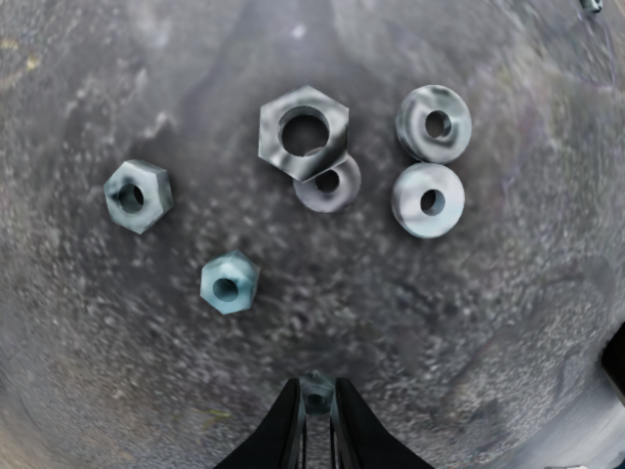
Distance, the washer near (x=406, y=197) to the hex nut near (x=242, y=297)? 2.1 inches
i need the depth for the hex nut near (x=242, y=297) 3.4 inches
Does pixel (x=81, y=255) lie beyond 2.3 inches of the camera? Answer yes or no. yes
